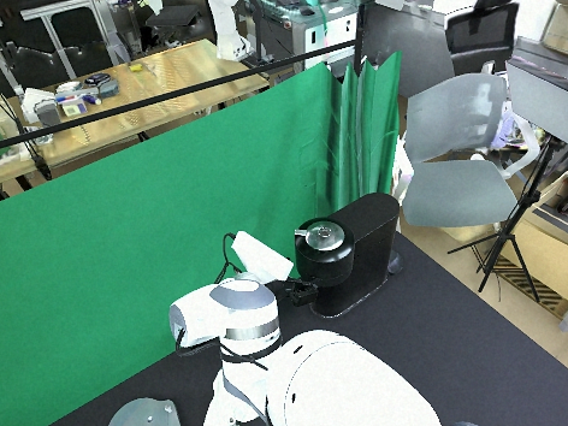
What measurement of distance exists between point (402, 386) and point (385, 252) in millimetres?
714

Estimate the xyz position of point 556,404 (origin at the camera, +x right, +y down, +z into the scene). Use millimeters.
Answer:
(618, 438, 871)

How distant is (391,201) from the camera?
0.954 m

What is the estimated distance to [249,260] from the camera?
724 mm

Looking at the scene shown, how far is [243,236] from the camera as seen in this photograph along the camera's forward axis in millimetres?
740

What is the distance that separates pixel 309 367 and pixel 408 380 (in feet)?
2.289

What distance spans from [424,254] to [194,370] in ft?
2.481

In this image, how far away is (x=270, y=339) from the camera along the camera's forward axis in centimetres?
57.8

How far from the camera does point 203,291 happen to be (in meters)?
0.637

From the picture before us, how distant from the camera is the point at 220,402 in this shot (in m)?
0.766

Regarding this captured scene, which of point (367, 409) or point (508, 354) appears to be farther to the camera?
point (508, 354)

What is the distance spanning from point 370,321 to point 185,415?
525 mm

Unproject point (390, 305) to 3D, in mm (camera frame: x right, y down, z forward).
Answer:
(300, 262, 1077)

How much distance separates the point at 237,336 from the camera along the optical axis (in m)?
0.565

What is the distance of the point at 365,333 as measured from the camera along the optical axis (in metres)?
1.020

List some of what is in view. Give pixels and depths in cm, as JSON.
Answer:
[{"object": "black coffee machine", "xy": [329, 250], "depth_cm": 84.1}]

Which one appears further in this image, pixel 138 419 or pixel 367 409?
pixel 138 419

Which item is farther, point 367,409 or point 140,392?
point 140,392
